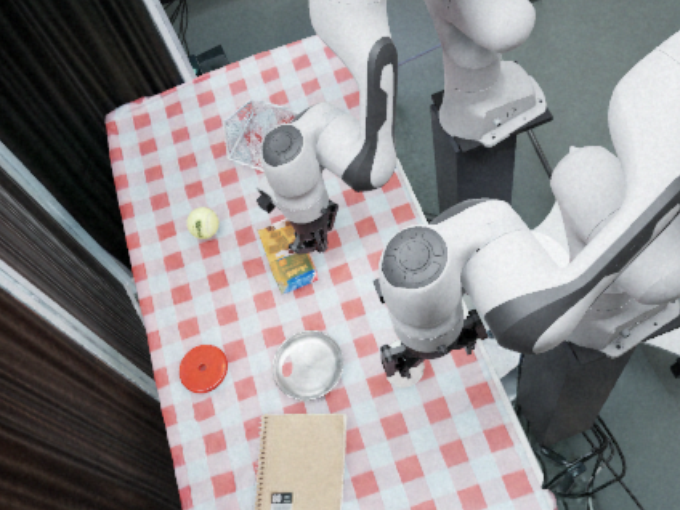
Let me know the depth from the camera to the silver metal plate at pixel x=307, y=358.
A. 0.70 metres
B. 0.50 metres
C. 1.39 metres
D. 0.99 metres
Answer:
C. 1.39 metres
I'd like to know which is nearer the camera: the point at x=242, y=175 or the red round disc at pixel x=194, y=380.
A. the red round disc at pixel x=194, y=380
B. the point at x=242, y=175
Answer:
A. the red round disc at pixel x=194, y=380
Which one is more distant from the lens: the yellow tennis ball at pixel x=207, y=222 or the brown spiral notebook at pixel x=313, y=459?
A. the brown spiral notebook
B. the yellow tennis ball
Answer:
B. the yellow tennis ball
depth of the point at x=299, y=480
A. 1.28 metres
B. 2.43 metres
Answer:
A. 1.28 metres
